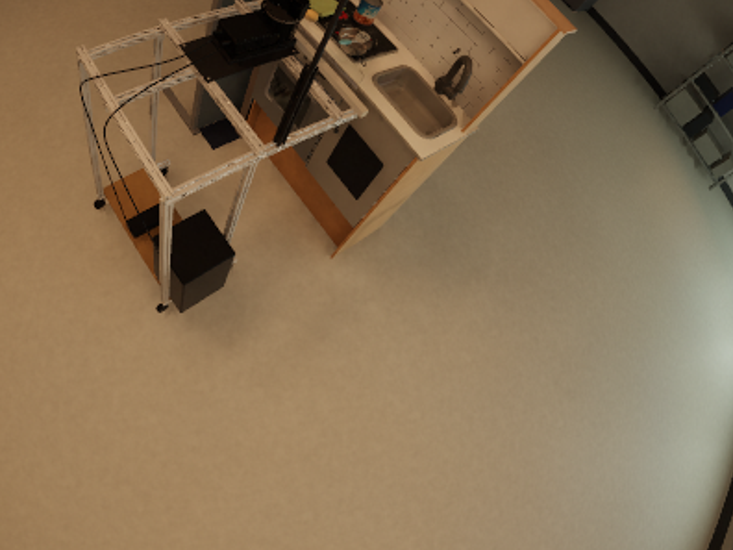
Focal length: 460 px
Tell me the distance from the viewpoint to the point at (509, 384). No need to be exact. 6 ft.
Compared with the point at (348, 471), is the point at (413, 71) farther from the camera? No.
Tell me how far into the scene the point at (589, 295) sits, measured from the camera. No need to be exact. 7 ft.
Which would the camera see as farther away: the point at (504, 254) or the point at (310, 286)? The point at (504, 254).
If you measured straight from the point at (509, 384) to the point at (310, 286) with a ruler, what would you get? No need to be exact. 3 ft.
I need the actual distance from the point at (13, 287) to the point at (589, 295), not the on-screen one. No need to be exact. 8 ft.
